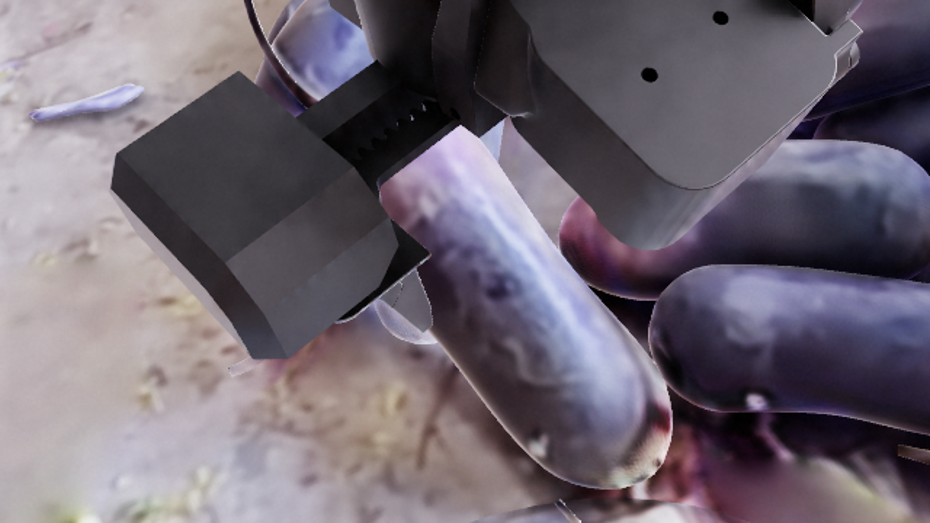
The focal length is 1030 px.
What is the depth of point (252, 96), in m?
0.230
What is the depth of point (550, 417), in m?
0.376
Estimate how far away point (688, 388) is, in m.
0.393
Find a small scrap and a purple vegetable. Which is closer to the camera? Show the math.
Small scrap: pixel (111, 102), depth ≈ 56.1 cm
Purple vegetable: pixel (717, 353), depth ≈ 38.2 cm
Depths: 38.2 < 56.1
Answer: purple vegetable
